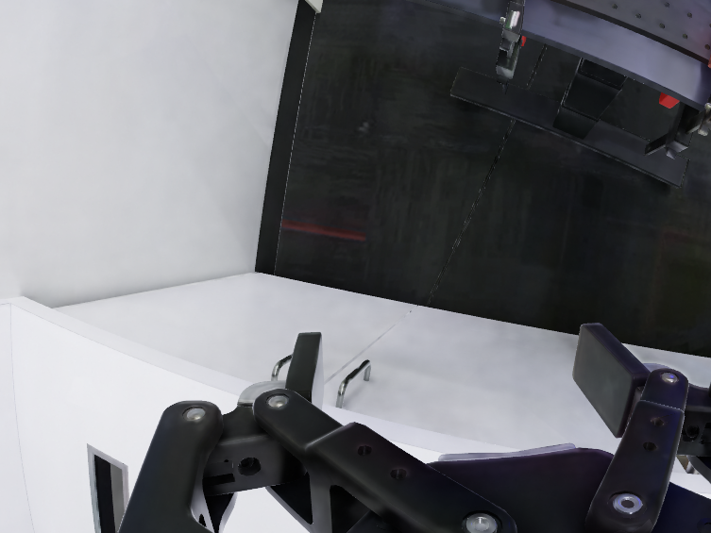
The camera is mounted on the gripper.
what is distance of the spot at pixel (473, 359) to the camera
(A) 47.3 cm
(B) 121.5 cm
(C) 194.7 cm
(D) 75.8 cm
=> D
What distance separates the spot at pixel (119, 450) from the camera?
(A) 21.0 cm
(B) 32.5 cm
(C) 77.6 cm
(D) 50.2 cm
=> D
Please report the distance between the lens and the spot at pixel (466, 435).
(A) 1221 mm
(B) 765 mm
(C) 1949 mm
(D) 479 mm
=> D
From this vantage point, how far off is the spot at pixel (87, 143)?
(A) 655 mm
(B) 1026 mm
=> A
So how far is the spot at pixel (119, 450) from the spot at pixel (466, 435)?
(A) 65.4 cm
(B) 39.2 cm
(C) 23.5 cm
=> B
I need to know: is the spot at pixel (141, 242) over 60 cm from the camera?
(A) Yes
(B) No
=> A
